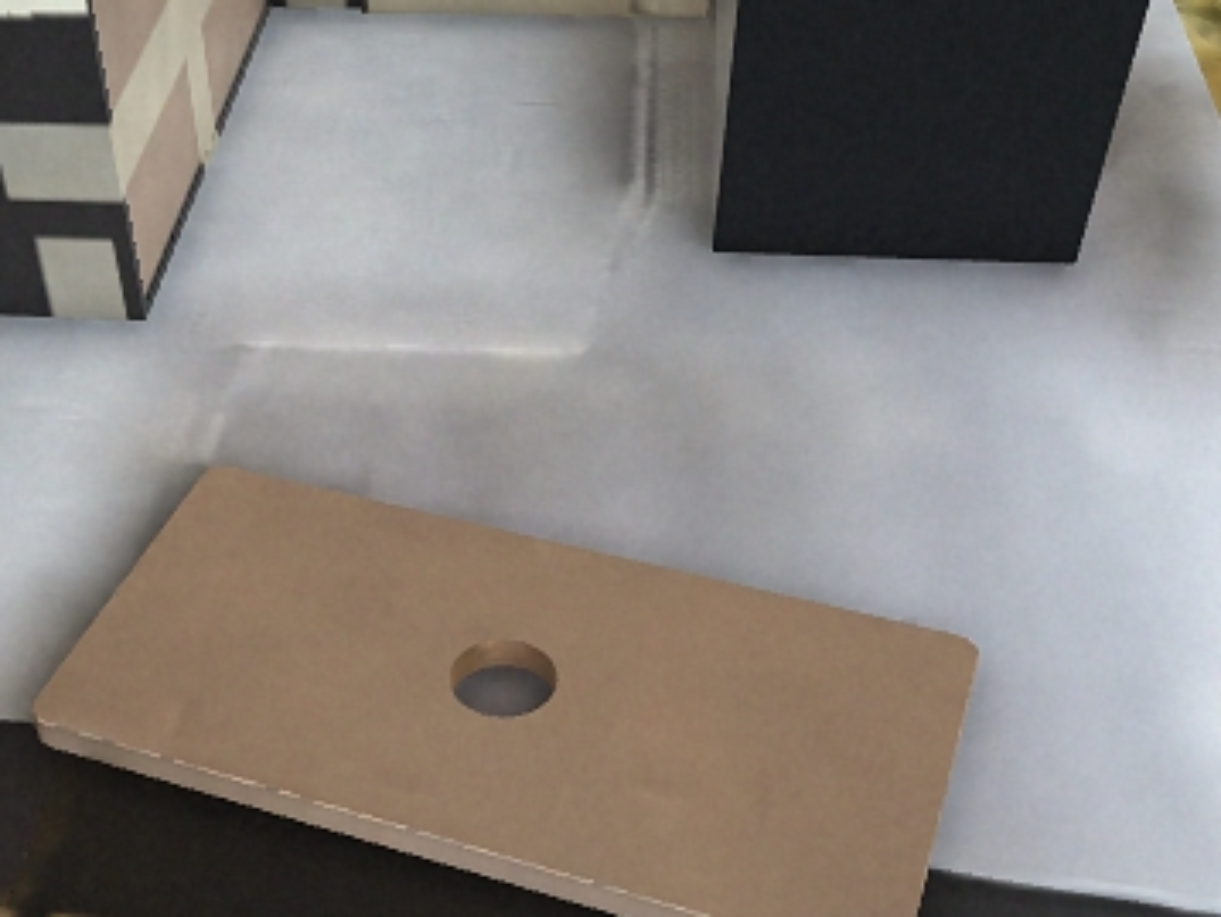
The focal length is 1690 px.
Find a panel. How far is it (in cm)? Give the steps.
Pixel: (758, 809)
Endpoints: (119, 585), (940, 820)
Apparent span = sqrt((940 - 119)^2 + (820 - 585)^2) = 854 px
True span: about 20.4 cm
Depth = focal length * true span / apparent span = 1690 * 20.4 / 854 = 40.4 cm
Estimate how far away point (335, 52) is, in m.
0.644
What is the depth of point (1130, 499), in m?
0.447
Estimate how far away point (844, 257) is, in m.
0.531
